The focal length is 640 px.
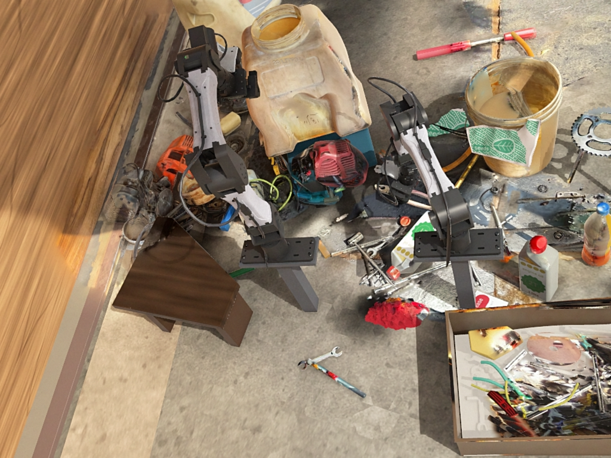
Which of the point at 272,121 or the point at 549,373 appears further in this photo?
the point at 272,121

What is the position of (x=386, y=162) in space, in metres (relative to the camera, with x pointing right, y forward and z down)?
(0.255, 2.005, -0.208)

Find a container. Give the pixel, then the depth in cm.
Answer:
(292, 40), 171.6 cm

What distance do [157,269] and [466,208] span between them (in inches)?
38.73

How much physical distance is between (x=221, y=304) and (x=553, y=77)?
1148mm

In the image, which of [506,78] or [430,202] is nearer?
[430,202]

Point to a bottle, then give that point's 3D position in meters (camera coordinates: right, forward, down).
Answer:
(597, 235), at (0.735, 1.615, 0.016)

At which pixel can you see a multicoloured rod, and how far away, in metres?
(338, 380), 1.764 metres

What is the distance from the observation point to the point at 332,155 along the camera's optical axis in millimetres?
1956

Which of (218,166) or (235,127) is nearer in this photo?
(218,166)

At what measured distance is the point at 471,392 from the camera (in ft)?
5.403

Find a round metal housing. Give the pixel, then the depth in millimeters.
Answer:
[135,223], 2265 millimeters

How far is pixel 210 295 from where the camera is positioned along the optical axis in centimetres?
185.2

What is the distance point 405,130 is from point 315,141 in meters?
0.706

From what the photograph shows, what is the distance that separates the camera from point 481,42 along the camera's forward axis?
90.82 inches

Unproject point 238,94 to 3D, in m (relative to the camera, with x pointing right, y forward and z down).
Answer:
(-0.158, 1.512, -0.317)

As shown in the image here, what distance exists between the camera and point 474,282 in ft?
5.950

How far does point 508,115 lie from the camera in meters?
1.942

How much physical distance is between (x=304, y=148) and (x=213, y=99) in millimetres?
935

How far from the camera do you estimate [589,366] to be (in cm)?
160.0

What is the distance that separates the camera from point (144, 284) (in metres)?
1.942

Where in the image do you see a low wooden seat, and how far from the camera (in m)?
[207,290], 1.866 m
